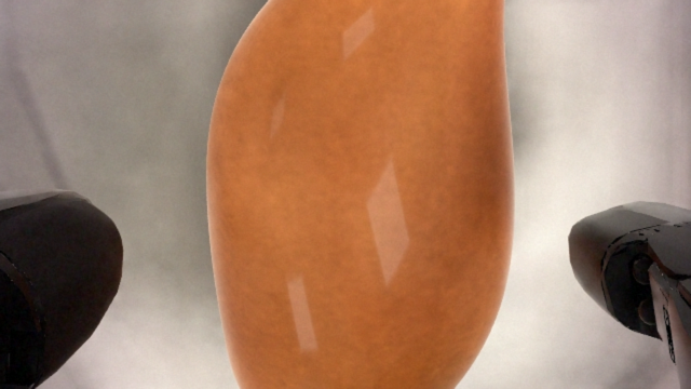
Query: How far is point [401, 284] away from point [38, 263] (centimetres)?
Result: Somewhere around 6.1 centimetres.
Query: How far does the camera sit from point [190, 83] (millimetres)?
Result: Around 162 millimetres.
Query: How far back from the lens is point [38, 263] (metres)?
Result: 0.103 metres or so.
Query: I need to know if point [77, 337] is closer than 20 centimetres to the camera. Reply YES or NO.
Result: YES
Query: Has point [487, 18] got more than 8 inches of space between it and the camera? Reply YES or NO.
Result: NO
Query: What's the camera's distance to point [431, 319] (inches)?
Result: Estimated at 4.9 inches.
